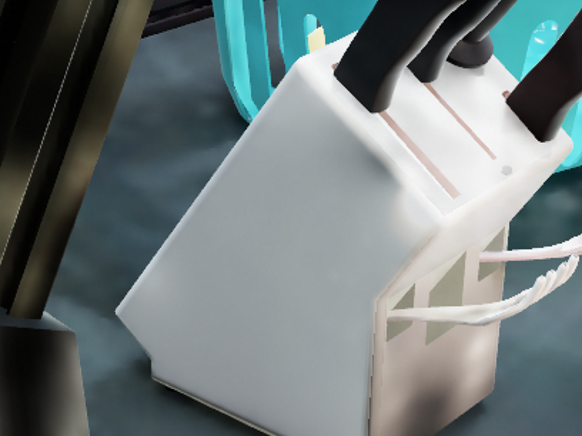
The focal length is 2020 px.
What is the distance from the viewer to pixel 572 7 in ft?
2.46

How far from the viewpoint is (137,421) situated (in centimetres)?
65.2

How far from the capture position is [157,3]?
0.93 metres

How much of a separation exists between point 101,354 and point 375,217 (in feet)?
0.49

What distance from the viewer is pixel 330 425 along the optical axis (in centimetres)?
61.9

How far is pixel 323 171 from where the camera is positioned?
1.916ft

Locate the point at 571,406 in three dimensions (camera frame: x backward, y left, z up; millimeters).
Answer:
(-668, -92, -62)

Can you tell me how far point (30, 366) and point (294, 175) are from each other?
27.1cm

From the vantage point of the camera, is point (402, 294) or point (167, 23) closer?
point (402, 294)

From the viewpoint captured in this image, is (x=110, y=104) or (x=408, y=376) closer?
(x=110, y=104)

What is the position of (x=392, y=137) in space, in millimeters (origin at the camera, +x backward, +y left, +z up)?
(-573, -29, 23)

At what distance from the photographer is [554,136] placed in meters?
0.60

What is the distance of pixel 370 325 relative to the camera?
59.4 centimetres

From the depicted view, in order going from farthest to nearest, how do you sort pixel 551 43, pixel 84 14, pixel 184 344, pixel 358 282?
pixel 551 43
pixel 184 344
pixel 358 282
pixel 84 14

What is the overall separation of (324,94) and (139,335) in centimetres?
12.8

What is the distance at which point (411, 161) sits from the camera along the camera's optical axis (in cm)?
57.0

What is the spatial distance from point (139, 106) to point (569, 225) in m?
0.20
